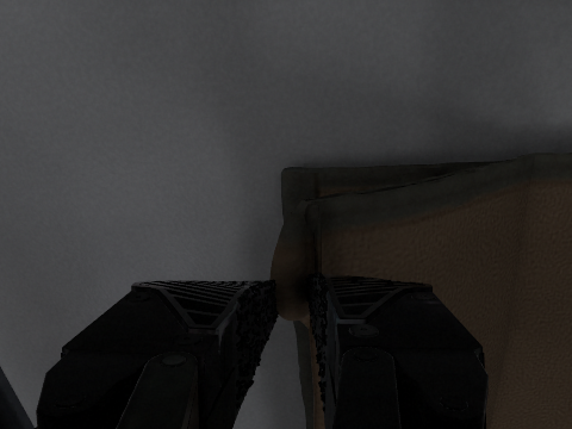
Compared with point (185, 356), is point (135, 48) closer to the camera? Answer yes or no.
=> No.
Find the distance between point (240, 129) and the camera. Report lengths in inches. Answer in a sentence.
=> The range from the camera to point (240, 129) is 8.2in.
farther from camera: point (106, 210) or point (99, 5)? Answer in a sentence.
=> Looking at point (106, 210) and point (99, 5), the one further back is point (106, 210).
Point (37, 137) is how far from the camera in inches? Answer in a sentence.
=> The depth at point (37, 137) is 9.0in.
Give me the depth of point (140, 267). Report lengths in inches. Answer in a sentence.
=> Point (140, 267) appears at a camera distance of 10.1in.
